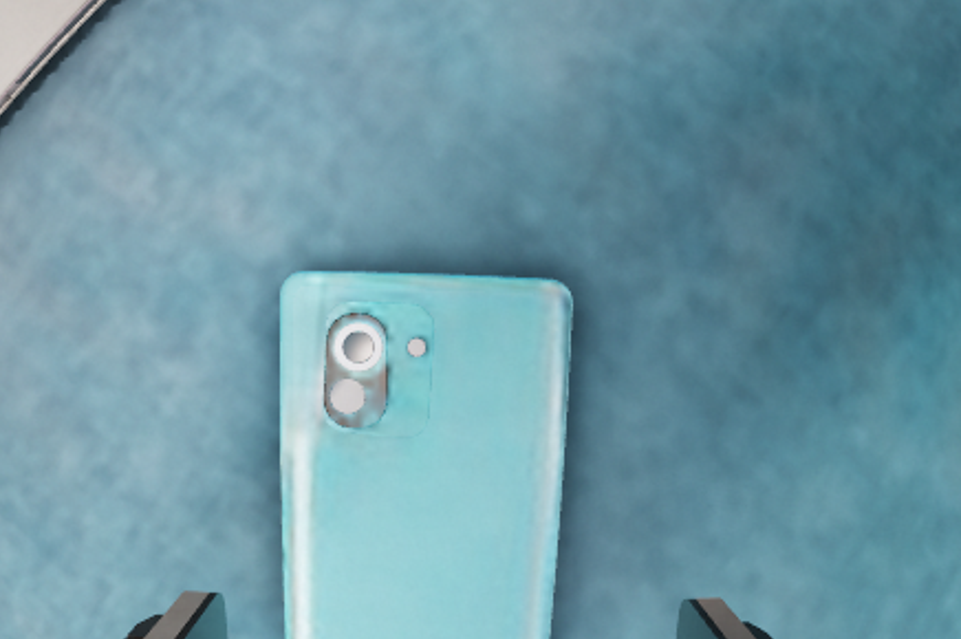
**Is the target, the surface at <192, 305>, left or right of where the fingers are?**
Left.

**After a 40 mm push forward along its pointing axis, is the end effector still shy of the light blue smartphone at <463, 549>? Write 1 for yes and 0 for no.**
1

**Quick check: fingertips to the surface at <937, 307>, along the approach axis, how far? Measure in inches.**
Around 2.7 in.

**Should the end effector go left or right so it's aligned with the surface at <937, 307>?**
Right.

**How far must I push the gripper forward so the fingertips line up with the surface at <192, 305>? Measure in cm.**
Around 7.0 cm.

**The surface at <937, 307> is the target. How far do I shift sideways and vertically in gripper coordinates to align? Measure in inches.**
Right by 5.8 in and up by 2.6 in.

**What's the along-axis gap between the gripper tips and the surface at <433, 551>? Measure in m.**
Around 0.060 m.

